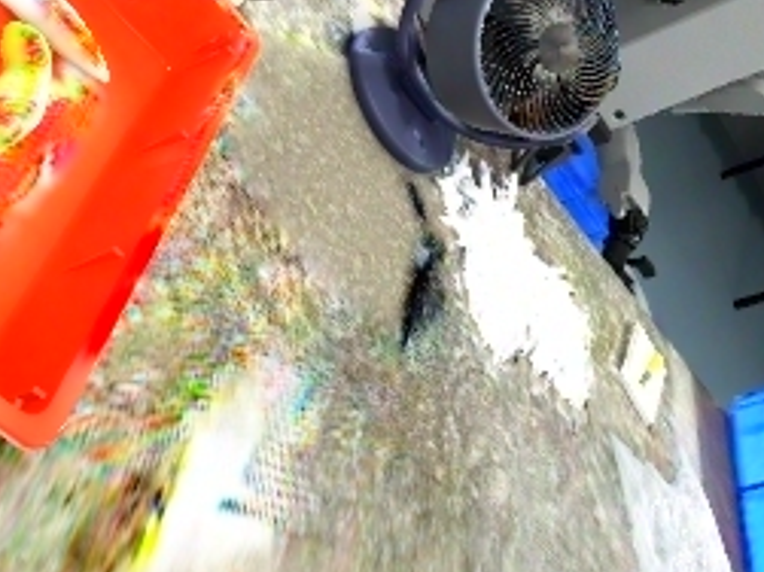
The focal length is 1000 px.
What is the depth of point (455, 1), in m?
1.102
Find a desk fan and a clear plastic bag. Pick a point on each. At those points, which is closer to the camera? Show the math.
Desk fan: at (394, 74), depth ≈ 119.0 cm
Clear plastic bag: at (689, 564), depth ≈ 142.0 cm
Compare the depths: 119.0 < 142.0
Answer: desk fan
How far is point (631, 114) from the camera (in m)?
2.097
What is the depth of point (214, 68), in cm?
86.1
